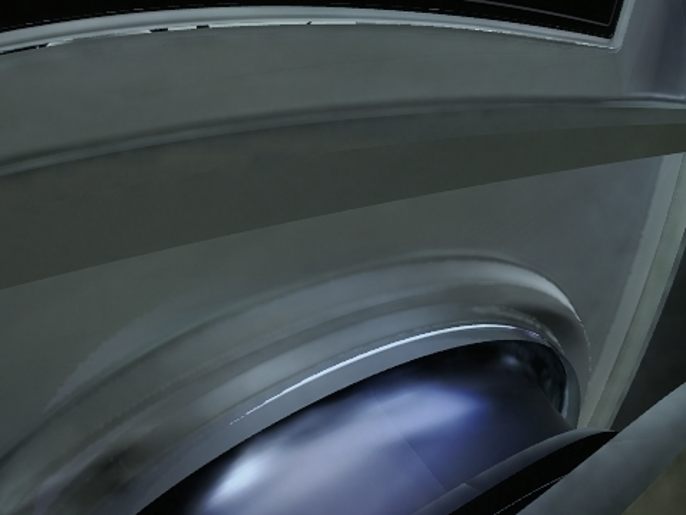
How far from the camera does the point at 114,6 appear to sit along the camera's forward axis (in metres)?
0.130

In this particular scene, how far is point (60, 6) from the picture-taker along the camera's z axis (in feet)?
0.398

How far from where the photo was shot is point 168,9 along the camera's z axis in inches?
5.49

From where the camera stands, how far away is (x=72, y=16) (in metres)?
0.125

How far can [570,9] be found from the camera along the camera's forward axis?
22.4cm
